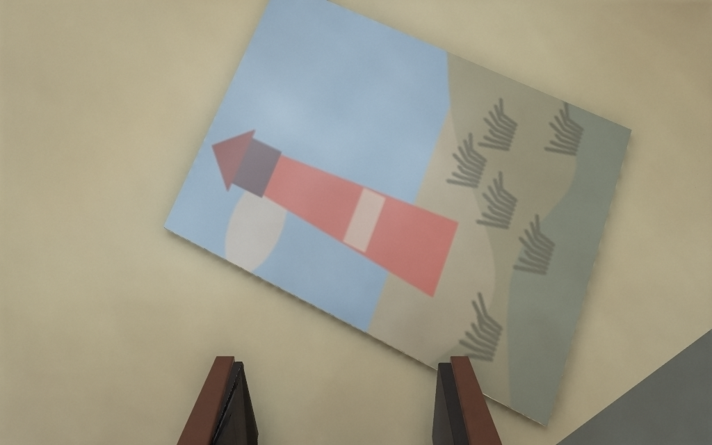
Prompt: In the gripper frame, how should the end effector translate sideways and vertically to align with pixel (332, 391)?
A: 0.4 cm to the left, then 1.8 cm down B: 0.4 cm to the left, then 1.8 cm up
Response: A

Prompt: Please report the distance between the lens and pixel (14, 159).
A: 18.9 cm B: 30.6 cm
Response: A

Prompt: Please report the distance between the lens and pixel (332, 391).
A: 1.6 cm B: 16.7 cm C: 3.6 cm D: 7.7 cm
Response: B

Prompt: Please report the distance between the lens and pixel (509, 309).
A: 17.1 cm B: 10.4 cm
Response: A

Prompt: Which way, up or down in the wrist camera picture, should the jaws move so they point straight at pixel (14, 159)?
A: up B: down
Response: A

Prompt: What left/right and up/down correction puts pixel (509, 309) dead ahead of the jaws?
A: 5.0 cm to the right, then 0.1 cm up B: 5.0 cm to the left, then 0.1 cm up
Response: A

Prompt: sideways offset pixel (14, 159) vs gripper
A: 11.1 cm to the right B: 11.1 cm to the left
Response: B

